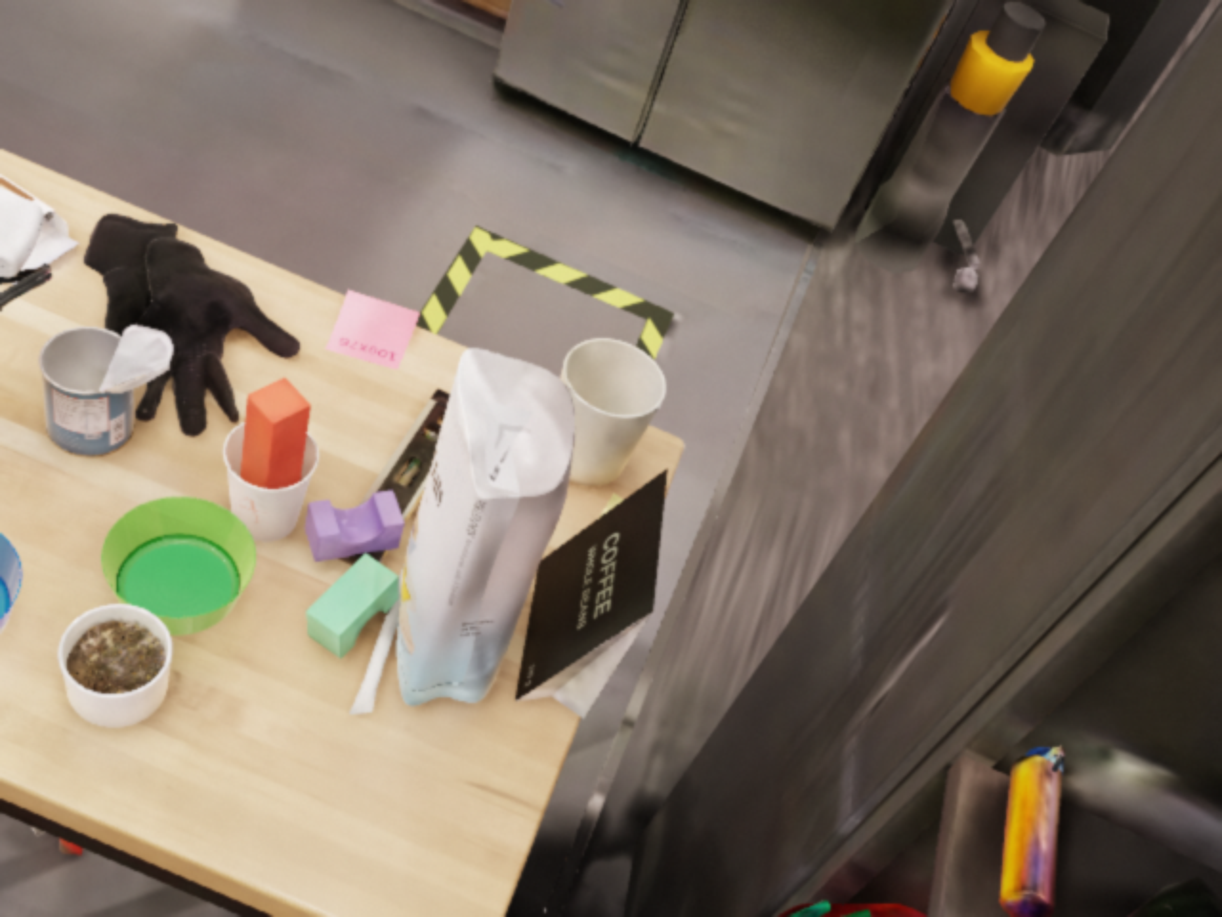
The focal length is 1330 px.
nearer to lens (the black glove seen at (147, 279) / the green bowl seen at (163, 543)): green bowl
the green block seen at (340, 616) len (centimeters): 8
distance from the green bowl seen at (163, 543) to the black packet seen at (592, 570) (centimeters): 37
